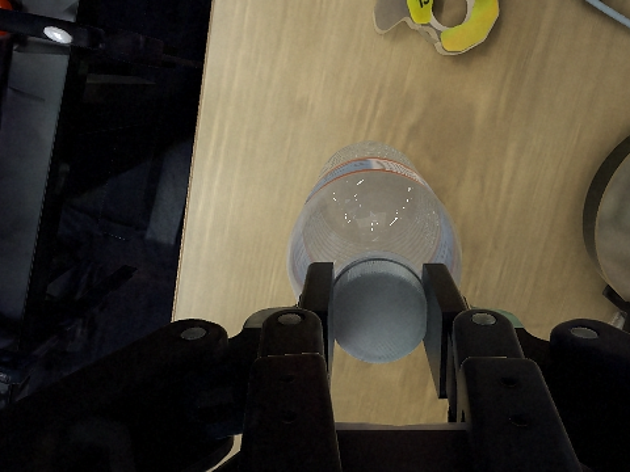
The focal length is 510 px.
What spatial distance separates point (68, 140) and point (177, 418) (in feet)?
1.236

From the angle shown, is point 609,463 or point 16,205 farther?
point 16,205

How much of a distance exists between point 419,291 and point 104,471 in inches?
3.25

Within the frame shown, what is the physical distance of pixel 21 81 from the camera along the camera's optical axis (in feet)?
1.276

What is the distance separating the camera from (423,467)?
0.065m

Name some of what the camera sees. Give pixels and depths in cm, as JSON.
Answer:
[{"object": "small yellow tape roll", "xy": [385, 19], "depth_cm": 30.1}]

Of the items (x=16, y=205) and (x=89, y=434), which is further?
(x=16, y=205)

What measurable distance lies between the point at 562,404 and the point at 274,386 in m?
0.057

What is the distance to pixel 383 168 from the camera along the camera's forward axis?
19.2cm

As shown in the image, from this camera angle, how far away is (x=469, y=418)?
0.067 m

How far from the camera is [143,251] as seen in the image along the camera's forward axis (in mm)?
1263

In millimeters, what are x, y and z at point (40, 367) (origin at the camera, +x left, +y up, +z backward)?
(704, -340, -1374)

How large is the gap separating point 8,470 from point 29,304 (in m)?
0.430

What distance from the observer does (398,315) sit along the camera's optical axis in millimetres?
136

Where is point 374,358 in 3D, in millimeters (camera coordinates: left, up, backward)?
(-17, -34, -140)

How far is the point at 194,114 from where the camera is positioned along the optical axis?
1.161 meters

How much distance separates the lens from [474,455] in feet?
0.198

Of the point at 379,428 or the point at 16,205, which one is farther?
the point at 16,205
